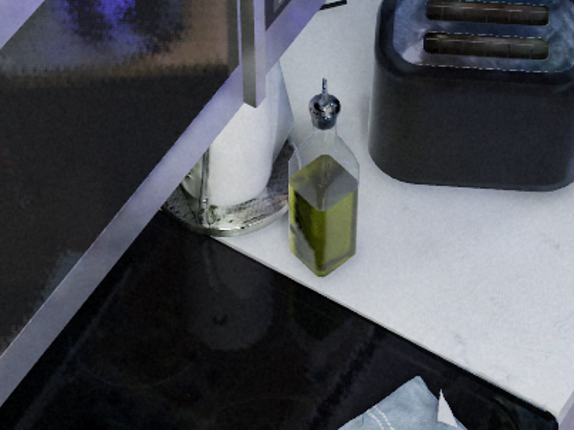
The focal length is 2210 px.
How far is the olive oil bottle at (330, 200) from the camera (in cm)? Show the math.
True size ~ 7.2 cm
Opposite edges: (288, 200), (357, 200)
Size in the image = 357 - 288 = 69 px
Distance from the camera = focal length * true size / size in the image = 2210 * 7.2 / 69 = 230.6 cm
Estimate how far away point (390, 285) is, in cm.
236.1
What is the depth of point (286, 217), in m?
2.415
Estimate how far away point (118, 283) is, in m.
2.365
